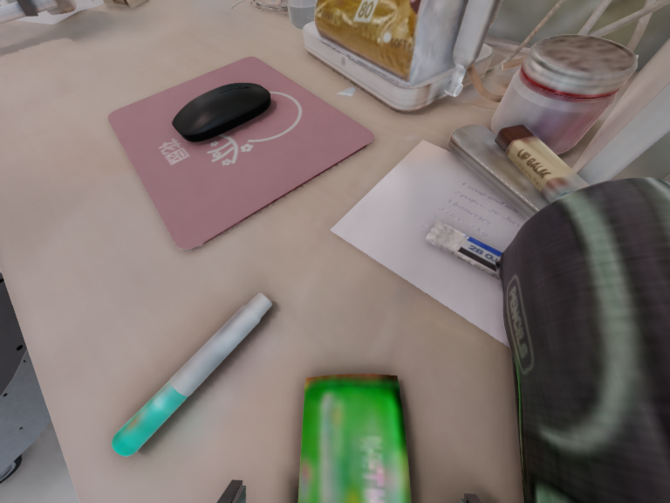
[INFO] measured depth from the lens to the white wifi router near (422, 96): 260 mm.
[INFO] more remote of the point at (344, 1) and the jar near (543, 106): The point at (344, 1).
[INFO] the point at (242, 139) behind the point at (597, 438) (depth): 191 mm.
